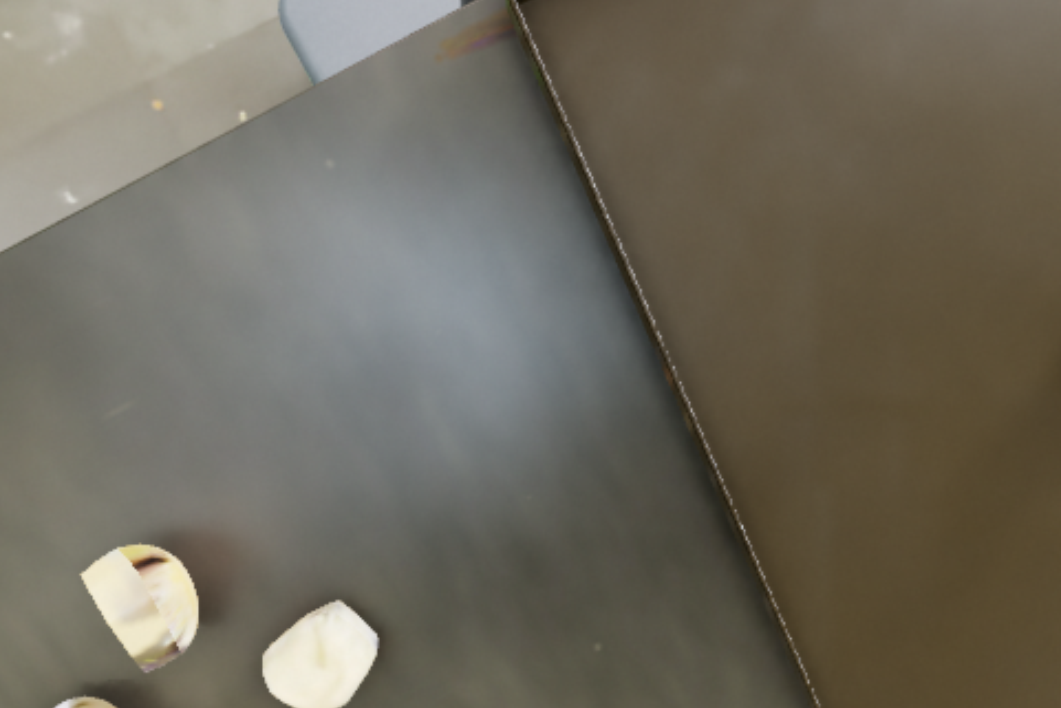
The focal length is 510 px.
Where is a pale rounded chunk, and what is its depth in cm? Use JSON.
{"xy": [301, 667], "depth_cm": 19.1}
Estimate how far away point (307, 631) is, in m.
0.20
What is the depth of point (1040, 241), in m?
0.21
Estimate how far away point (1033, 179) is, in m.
0.21
